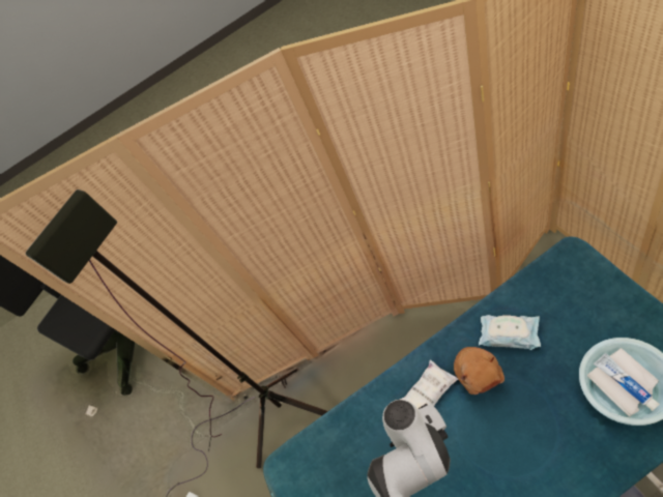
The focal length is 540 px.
**Let me know the depth of the white towel near <630, 401>. Answer in feet.**
5.2 ft

**Need depth of the brown plush toy near <470, 359> from the camera. Answer in feet.**
5.5 ft

**Would you say the black tripod stand near <83, 233> is behind the light blue wet wipes pack near <518, 337>, depth-wise, from the camera's view? (yes/no)**
No

**depth of the toothpaste tube near <612, 372>
Answer in feet.**
5.3 ft

